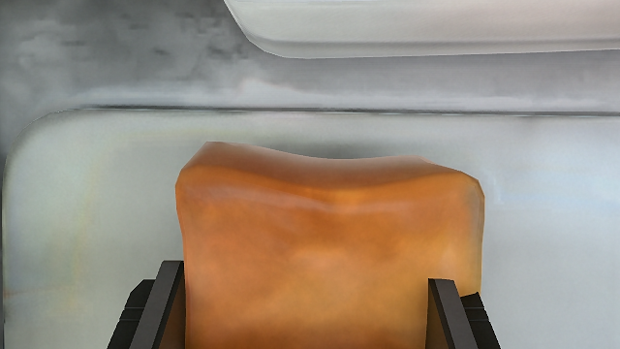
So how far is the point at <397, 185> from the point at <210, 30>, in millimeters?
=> 145 millimeters
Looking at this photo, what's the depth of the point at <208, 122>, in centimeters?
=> 21.6 centimeters
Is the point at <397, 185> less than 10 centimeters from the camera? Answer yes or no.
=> no
